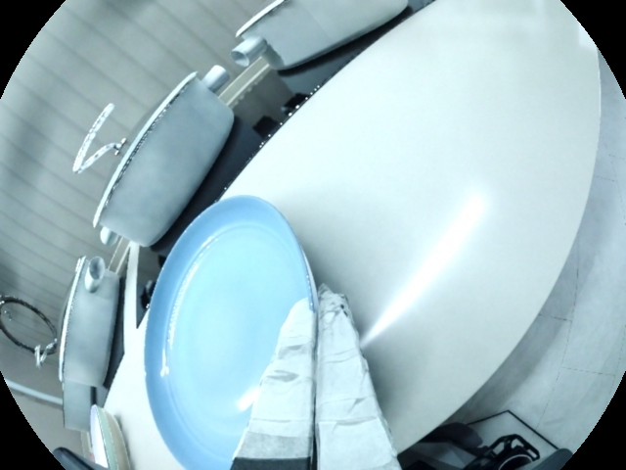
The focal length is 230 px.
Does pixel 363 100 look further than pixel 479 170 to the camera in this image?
Yes

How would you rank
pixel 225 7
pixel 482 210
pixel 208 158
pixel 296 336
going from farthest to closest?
1. pixel 225 7
2. pixel 208 158
3. pixel 482 210
4. pixel 296 336

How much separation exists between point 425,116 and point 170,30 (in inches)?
26.00

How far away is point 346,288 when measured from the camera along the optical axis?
0.119 m

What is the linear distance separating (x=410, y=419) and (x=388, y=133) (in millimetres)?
168

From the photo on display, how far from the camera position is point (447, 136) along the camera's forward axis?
12.0cm

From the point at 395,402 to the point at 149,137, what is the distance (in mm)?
344

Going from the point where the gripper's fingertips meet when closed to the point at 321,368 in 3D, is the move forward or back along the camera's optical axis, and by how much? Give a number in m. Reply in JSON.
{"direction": "back", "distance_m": 0.034}

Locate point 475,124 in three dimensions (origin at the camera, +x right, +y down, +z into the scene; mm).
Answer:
(101, -69, 111)

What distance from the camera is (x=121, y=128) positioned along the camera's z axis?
42.9 cm

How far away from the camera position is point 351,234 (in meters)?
0.131

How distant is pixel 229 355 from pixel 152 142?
26.6 cm

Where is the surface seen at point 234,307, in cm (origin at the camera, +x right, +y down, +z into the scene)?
(-5.1, 4.7, 14.1)

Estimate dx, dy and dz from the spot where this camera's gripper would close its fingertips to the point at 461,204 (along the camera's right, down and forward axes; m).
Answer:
(0.074, -0.043, 0.010)

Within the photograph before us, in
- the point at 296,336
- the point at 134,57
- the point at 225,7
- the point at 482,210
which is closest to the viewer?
the point at 296,336

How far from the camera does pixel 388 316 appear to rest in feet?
0.327

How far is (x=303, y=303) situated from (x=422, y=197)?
82 mm

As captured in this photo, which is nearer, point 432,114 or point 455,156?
point 455,156

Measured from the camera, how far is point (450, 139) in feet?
0.387

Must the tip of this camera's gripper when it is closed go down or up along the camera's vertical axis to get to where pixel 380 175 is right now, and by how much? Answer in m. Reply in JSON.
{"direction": "up", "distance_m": 0.064}

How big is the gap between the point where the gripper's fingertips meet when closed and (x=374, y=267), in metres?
0.041

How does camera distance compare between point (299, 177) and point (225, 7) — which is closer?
point (299, 177)

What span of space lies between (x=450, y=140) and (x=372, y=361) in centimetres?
13.0

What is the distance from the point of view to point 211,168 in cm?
31.2

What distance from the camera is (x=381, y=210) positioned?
12.7 centimetres

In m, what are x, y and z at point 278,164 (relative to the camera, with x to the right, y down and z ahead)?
(-0.032, -0.066, 0.211)

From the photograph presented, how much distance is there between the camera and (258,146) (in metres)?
0.248
